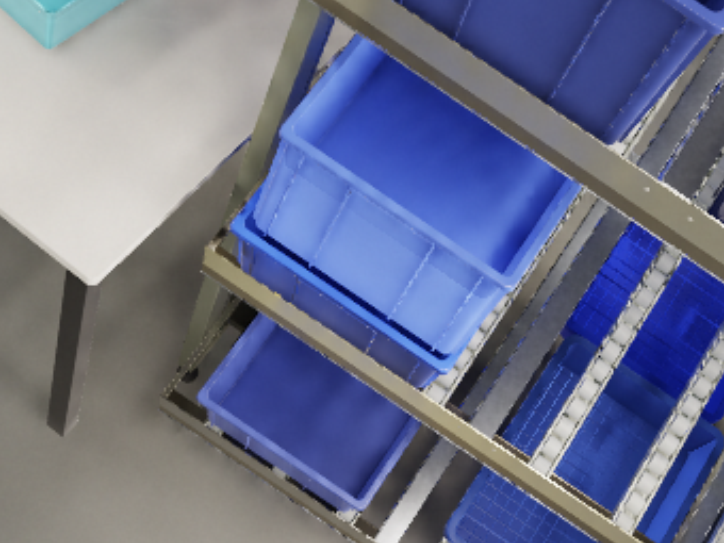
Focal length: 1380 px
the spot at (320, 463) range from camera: 2.46 m
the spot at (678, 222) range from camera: 1.52 m
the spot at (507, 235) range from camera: 1.89 m
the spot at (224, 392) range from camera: 2.47 m
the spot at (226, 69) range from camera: 2.18 m
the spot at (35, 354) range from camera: 2.66 m
